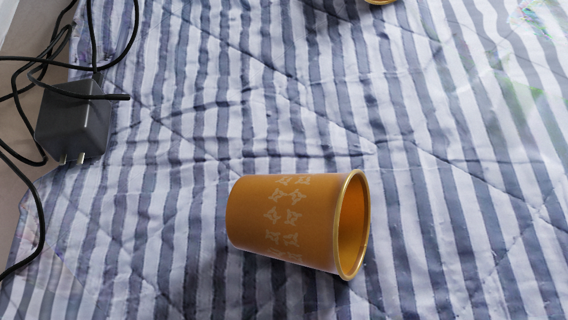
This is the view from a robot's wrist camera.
Question: Please tell me the depth of pixel column 211, row 269 as seen from the camera. In mm, please. Tell me briefly.
Answer: Estimated at 386 mm.

Question: What depth does the camera see the orange-brown paper cup at column 279, row 206 at (mm)? Answer in a sentence.
Answer: It's roughly 332 mm from the lens.

Question: How far is pixel column 237, row 308 from me, looking through this camera (mm)? Answer in a sentence.
Answer: It's about 366 mm away.

Question: Of pixel column 355, row 131 and pixel column 407, row 246, which has the smaller depth? Tell me briefly.
Answer: Pixel column 407, row 246, I think.

Question: Please compute the straight-line distance between the orange-brown paper cup at column 279, row 206 and pixel column 355, row 131. In mm, please. Tell me briefly.
Answer: About 123 mm.

Question: Pixel column 417, row 51 is how far from the camera (mm)? Tell me briefly.
Answer: Close to 462 mm.

Question: how far away is pixel column 370, row 281 from the camera in this shot
In mm, please. Answer in a sentence.
Answer: It's 356 mm away.

